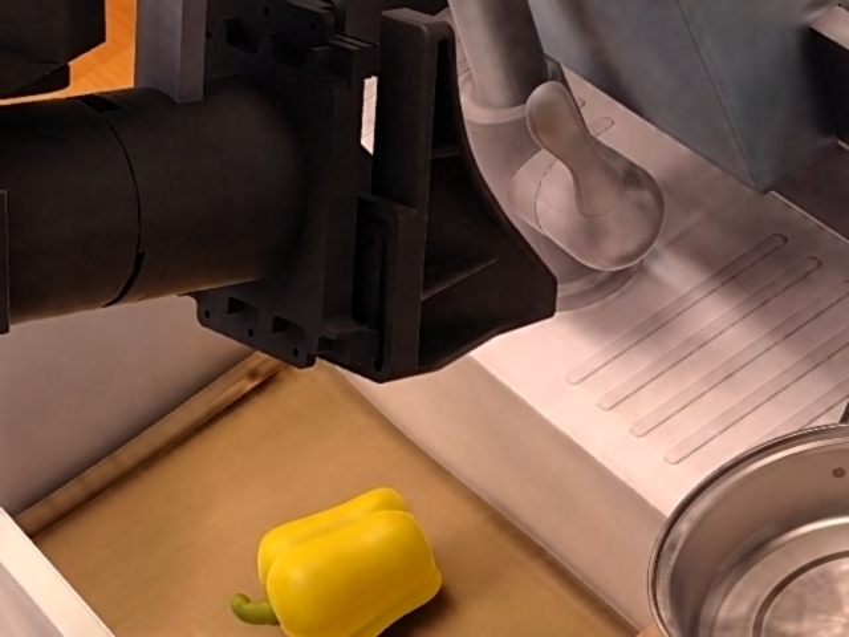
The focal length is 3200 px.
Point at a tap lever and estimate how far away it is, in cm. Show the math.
Location: (626, 210)
Endpoints: (538, 222), (614, 149)
Apparent size = √((614 − 538)² + (222 − 149)²) = 105 px
True size ≈ 3.3 cm
Distance = focal length × true size ÷ apparent size = 3200 × 3.3 ÷ 105 = 100.6 cm
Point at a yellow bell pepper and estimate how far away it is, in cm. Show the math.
Location: (370, 542)
Endpoints: (236, 616), (427, 542)
Apparent size = √((427 − 236)² + (616 − 542)²) = 205 px
True size ≈ 7.1 cm
Distance = focal length × true size ÷ apparent size = 3200 × 7.1 ÷ 205 = 110.8 cm
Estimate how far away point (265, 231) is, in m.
0.856
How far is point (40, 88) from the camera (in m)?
0.809
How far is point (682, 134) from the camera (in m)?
1.007
